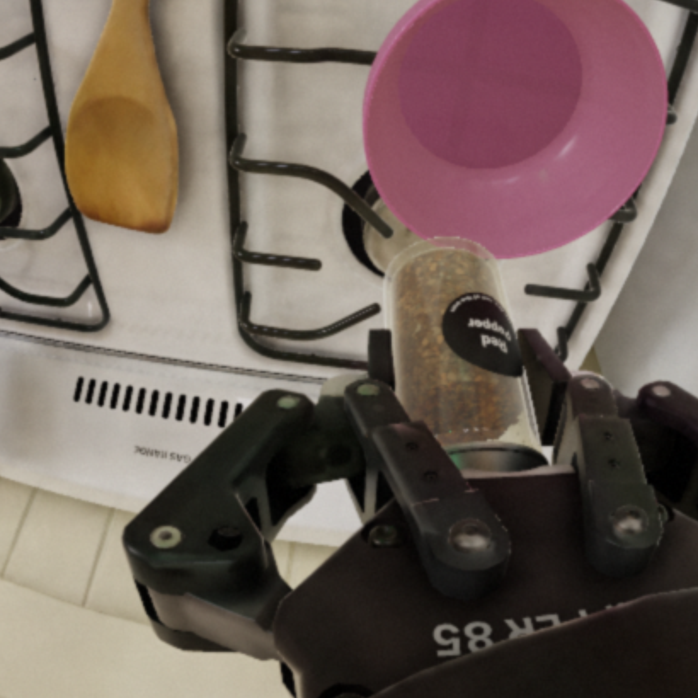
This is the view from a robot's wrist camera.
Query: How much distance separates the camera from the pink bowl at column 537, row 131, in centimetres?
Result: Looks like 21.9 centimetres.
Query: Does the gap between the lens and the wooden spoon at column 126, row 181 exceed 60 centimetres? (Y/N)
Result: N
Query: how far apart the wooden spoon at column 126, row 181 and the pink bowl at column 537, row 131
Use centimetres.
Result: My estimate is 21.4 centimetres.
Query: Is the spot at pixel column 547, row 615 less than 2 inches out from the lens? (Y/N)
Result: N
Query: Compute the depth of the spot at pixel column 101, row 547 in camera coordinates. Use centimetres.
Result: I'd estimate 41.6 centimetres.
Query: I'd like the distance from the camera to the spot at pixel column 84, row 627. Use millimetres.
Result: 347 millimetres from the camera.
